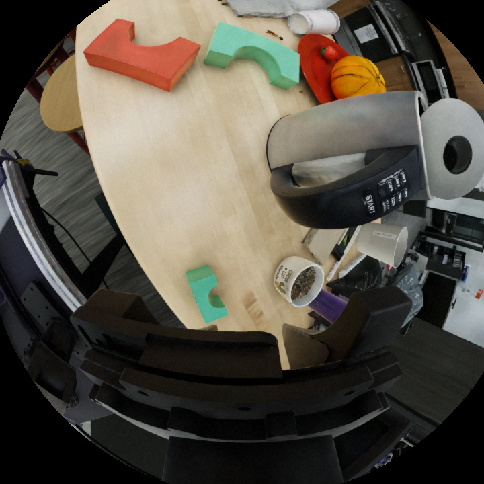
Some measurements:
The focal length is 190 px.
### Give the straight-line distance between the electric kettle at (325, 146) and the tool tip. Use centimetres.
19.5 centimetres

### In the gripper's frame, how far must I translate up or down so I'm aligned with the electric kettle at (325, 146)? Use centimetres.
up by 15.2 centimetres

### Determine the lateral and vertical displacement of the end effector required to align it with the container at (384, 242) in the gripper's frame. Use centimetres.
right by 30.7 centimetres and down by 1.9 centimetres

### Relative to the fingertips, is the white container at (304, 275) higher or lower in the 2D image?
higher

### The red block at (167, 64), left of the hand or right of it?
left

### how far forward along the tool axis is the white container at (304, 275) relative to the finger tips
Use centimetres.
16.1 centimetres

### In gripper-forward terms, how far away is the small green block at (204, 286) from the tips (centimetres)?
8.7 centimetres

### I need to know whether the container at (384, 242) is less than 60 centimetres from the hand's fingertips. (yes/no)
yes

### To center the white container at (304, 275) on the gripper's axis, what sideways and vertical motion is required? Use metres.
right by 0.098 metres and down by 0.055 metres

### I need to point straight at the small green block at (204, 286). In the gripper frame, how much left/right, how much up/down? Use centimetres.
left by 6.0 centimetres and down by 1.9 centimetres

